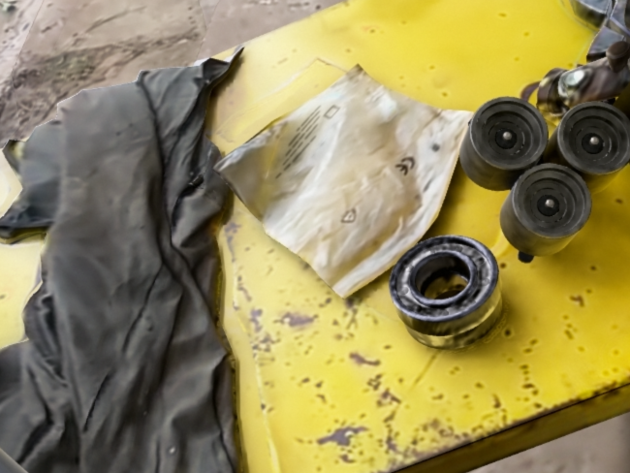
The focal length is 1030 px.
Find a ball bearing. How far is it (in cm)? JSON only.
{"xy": [431, 249], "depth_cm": 52.2}
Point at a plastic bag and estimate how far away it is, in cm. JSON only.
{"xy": [357, 136], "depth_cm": 60.2}
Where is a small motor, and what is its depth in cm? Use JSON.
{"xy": [490, 138], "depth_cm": 50.2}
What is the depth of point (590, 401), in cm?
48.1
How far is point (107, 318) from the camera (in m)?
0.585
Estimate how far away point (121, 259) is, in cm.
60.9
